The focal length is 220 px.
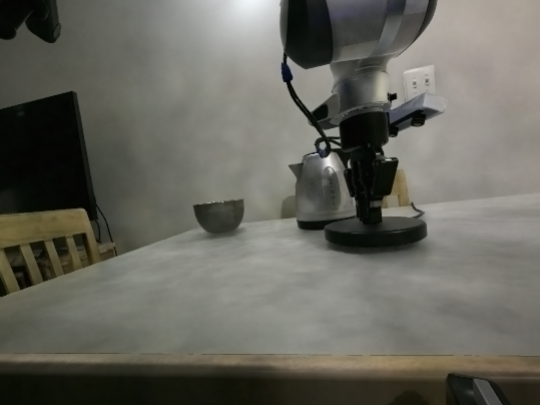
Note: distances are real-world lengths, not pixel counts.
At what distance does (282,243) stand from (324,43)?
0.33 m

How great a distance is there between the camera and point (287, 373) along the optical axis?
12.4 centimetres

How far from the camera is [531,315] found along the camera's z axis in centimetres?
14.9

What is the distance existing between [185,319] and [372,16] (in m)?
0.37

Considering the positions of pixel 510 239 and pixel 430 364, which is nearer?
pixel 430 364

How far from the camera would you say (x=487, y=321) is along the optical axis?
148mm

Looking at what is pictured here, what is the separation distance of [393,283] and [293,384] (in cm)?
14.9

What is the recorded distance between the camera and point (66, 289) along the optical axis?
0.33 m

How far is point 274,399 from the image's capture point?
125 mm

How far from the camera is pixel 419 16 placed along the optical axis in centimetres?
26.4

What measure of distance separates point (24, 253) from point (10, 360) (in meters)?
0.77

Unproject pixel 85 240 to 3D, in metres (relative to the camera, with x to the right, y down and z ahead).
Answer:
(-0.723, 0.153, 0.867)

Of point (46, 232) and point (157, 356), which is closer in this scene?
point (157, 356)

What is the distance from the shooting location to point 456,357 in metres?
0.12

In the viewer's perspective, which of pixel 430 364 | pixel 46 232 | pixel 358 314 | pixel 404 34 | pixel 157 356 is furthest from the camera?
pixel 46 232

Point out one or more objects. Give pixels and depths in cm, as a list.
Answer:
- bowl [225,218]: 65.4 cm

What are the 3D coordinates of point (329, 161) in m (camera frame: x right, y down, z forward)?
(0.144, -0.095, 0.554)

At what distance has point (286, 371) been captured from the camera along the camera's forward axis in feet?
0.41
